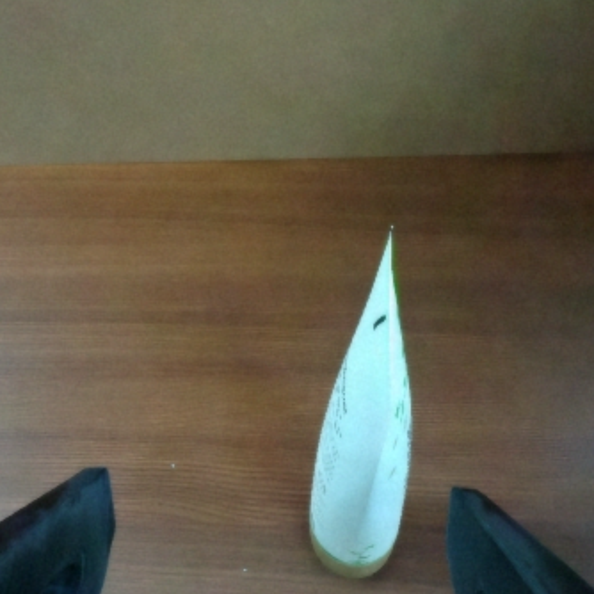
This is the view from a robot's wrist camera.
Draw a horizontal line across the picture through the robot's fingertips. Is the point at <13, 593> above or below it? below
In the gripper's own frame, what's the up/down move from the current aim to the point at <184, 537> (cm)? down 18.0 cm
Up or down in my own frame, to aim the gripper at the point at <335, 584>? down
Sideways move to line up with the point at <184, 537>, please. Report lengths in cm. left 7.2 cm
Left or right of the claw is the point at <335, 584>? right
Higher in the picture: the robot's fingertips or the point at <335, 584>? the robot's fingertips
